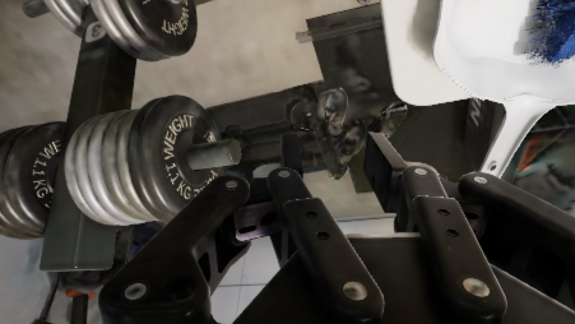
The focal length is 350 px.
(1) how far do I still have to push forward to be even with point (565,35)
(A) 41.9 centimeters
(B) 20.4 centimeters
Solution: (B)
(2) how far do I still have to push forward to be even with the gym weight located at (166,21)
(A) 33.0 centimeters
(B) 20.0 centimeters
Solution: (A)
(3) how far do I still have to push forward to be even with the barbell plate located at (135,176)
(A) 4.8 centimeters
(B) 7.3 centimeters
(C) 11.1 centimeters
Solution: (C)
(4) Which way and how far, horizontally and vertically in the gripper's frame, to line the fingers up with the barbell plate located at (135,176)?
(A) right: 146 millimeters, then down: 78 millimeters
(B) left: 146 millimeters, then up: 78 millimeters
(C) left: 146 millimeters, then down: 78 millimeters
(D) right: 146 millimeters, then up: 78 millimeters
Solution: (C)
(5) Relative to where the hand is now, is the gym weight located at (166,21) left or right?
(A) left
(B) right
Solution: (A)
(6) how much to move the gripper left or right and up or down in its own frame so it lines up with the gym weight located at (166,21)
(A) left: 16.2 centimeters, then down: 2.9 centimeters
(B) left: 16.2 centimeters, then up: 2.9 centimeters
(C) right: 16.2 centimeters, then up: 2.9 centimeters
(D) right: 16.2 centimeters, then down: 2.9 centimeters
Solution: (B)
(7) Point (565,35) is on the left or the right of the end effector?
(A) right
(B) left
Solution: (A)
